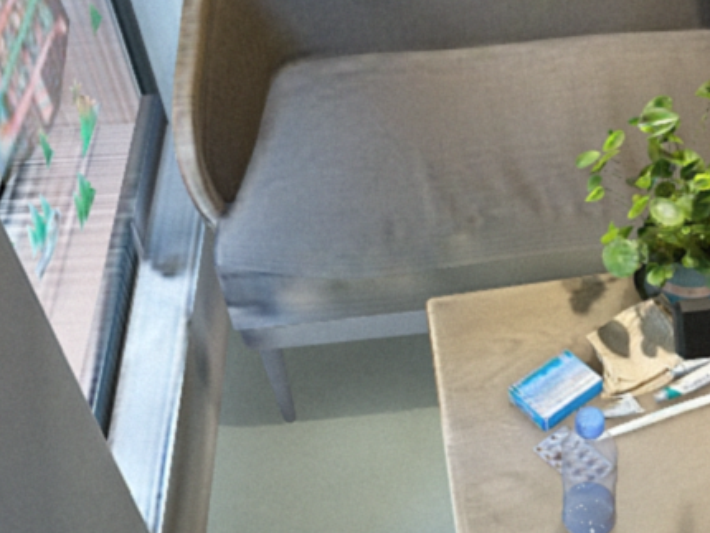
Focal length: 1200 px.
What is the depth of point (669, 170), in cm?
160.8
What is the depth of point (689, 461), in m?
1.55
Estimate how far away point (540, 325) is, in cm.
173.1
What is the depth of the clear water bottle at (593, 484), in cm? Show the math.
Actual size ≈ 6.1 cm
Edges: (563, 484), (615, 484)
Size in the image = 615 − 563 = 52 px
Depth = focal length × actual size ÷ size in the image = 1200 × 6.1 ÷ 52 = 140.8 cm
